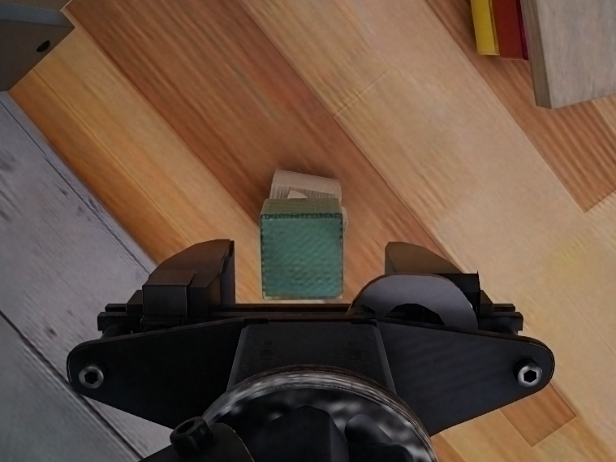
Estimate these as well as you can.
Query: Roughly how far is point (x=376, y=48) from the red block at (x=511, y=18) in the actual scene (m)? Tell me briefly.
Result: The distance of point (x=376, y=48) from the red block at (x=511, y=18) is about 0.069 meters.
Query: Roughly how far is the green cube at (x=318, y=242) from point (x=346, y=122) in the actual scene (m)? Tell me briefly.
Result: The distance of the green cube at (x=318, y=242) from point (x=346, y=122) is about 0.092 meters.
Query: Roughly how far is point (x=588, y=273) from point (x=285, y=380) in the actual scene (m)? Tell me briefly.
Result: The distance of point (x=588, y=273) from point (x=285, y=380) is about 0.263 meters.
Query: Roughly how far is point (x=93, y=98) from point (x=437, y=36) in the actual scene (m)? Tell me briefly.
Result: The distance of point (x=93, y=98) from point (x=437, y=36) is about 0.152 meters.
Query: What's the depth to point (x=346, y=122) (m)? Tell me briefly.
Result: From where the picture was taken, point (x=346, y=122) is about 0.304 meters away.
Query: Does the camera see the red block at (x=511, y=18) from a shorter distance than point (x=93, y=98)? Answer yes or no.
Result: Yes.
